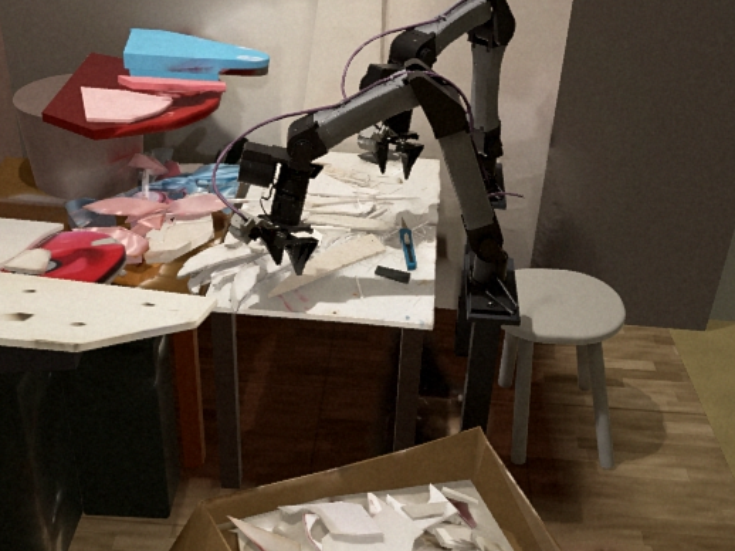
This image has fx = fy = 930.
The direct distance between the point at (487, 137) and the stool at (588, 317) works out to 0.46 meters.
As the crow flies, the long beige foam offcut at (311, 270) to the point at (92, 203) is 0.50 meters.
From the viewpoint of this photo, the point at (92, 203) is 1.94 meters away.
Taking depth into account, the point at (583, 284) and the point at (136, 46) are 1.16 meters apart.
